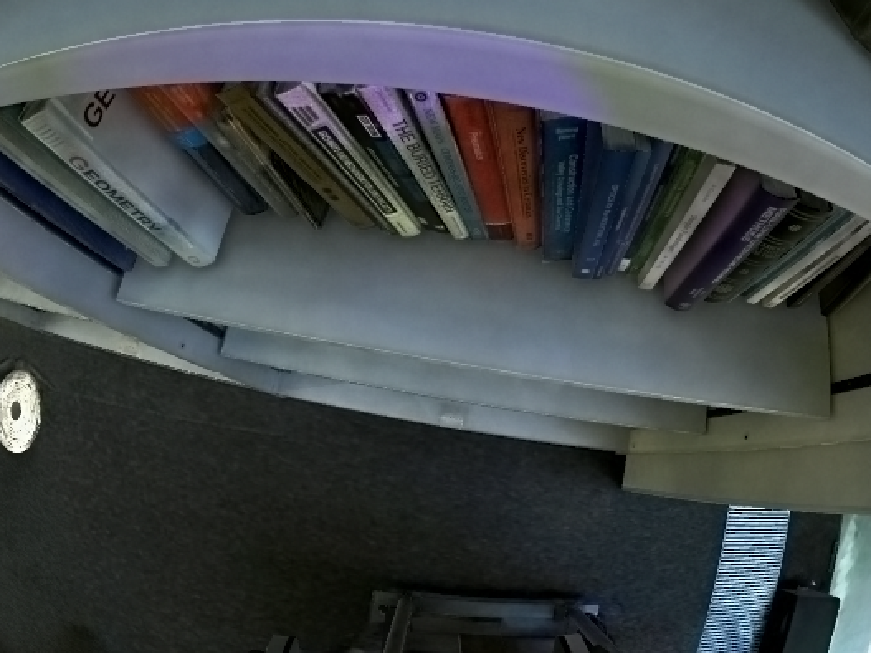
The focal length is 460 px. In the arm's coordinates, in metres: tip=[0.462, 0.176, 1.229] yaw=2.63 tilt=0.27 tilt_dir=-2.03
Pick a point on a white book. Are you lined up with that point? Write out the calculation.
White book: pixel (103, 133)
Going straight down, the gripper lands at: (426, 470)
Error right in the picture ~ -0.262 m
Error up in the picture ~ 0.290 m
Picture right, in the arm's axes = (cos(yaw), sin(yaw)) = (cos(2.63), sin(2.63)) = (-0.872, 0.490)
Picture up, in the arm's axes = (-sin(yaw), cos(yaw)) = (-0.490, -0.872)
Move = error right * picture right + error up * picture up = -0.262 * (-0.872, 0.490) + 0.290 * (-0.490, -0.872) = (0.086, -0.381) m
Goal = tip + move = (0.462, 0.176) + (0.086, -0.381) = (0.548, -0.205) m
Length of the move = sqrt(0.086**2 + (-0.381)**2) = 0.391 m
Lined up (within 0.02 m)? 0.391 >= 0.02, so no
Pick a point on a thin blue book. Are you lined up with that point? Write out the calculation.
Thin blue book: pixel (627, 202)
Going straight down, the gripper lands at: (426, 470)
Error right in the picture ~ 0.161 m
Error up in the picture ~ 0.244 m
Picture right, in the arm's axes = (cos(yaw), sin(yaw)) = (cos(2.63), sin(2.63)) = (-0.872, 0.490)
Picture up, in the arm's axes = (-sin(yaw), cos(yaw)) = (-0.490, -0.872)
Move = error right * picture right + error up * picture up = 0.161 * (-0.872, 0.490) + 0.244 * (-0.490, -0.872) = (-0.260, -0.134) m
Goal = tip + move = (0.462, 0.176) + (-0.260, -0.134) = (0.202, 0.042) m
Length of the move = sqrt((-0.260)**2 + (-0.134)**2) = 0.292 m
Lined up (within 0.02 m)? 0.292 >= 0.02, so no
